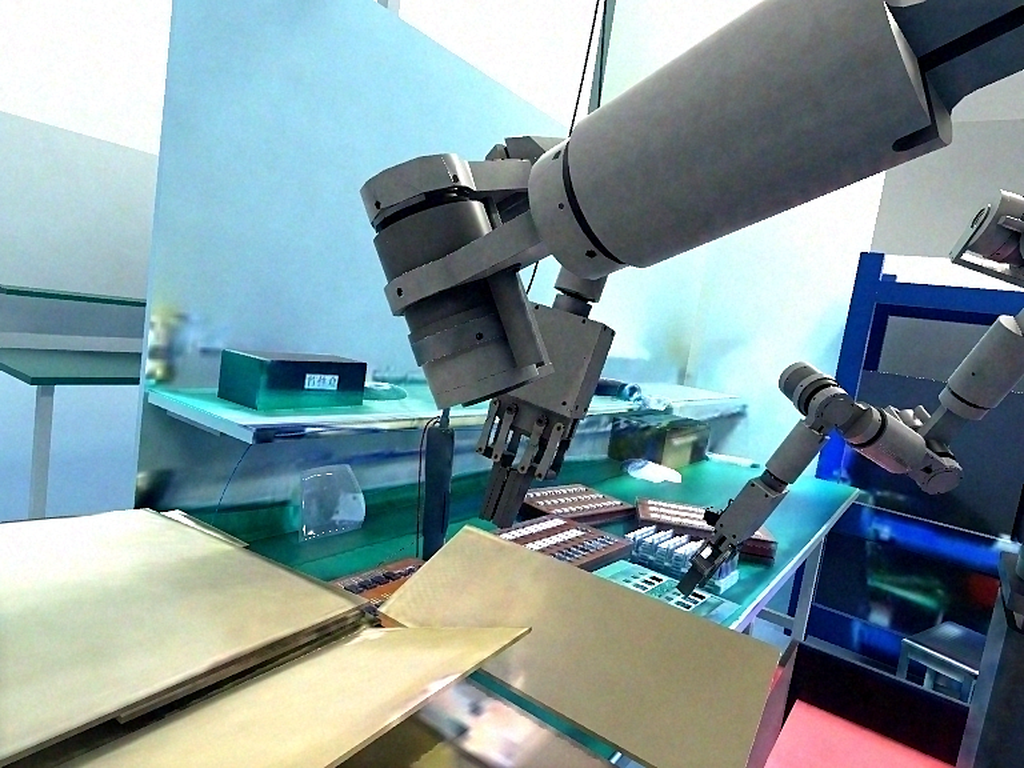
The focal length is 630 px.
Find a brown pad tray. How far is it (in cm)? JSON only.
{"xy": [570, 552], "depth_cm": 108.7}
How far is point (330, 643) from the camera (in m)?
0.420
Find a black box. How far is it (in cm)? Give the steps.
Position in the image: (346, 382)
Endpoints: (218, 378), (365, 384)
Span in pixels = sqrt((365 - 218)^2 + (384 - 378)^2) = 147 px
Physical span ≈ 21.7 cm
Depth = focal length * physical span / span in pixels = 630 * 21.7 / 147 = 93.0 cm
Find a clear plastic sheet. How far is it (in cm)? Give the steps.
Position in the image: (343, 494)
Endpoints: (320, 466), (334, 534)
Span in pixels = sqrt((334 - 320)^2 + (534 - 466)^2) = 69 px
Physical span ≈ 12.9 cm
Depth = focal length * physical span / span in pixels = 630 * 12.9 / 69 = 117.8 cm
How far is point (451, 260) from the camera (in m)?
0.339
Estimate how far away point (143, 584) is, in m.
0.426
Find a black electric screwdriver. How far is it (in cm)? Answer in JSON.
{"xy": [440, 438], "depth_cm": 96.2}
